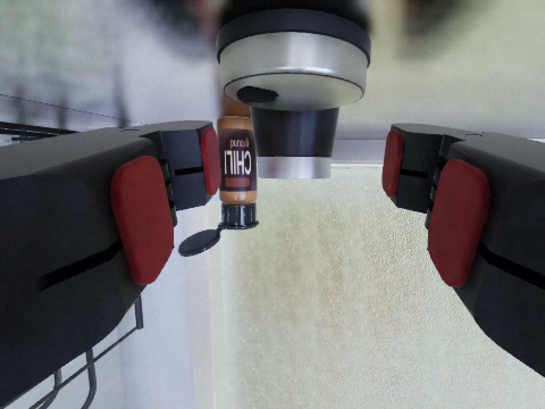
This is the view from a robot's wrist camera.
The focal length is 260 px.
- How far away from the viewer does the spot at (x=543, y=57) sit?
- 9.5 cm.
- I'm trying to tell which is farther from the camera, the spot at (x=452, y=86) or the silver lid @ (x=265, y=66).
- The spot at (x=452, y=86).
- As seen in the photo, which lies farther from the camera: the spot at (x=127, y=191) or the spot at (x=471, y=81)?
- The spot at (x=471, y=81).
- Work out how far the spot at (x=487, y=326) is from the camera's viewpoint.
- 5.8 cm.
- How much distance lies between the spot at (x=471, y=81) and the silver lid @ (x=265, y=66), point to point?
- 12.0 cm.
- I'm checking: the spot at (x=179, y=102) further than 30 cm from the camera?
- No.
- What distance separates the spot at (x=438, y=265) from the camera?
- 7.6 cm.
